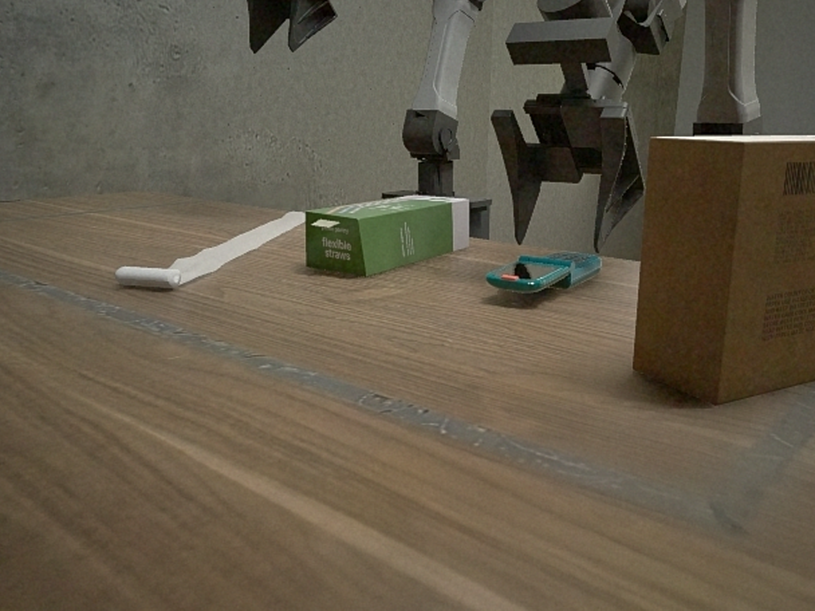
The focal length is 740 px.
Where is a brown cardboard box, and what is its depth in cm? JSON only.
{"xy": [807, 232], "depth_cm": 40.0}
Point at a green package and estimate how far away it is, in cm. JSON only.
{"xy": [386, 243], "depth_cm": 71.1}
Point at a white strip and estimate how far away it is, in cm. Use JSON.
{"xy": [279, 227], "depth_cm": 97.4}
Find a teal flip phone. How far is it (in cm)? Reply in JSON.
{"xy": [516, 274], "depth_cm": 60.8}
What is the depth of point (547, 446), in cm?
34.7
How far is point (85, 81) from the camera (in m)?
1.301
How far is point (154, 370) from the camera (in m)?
0.442
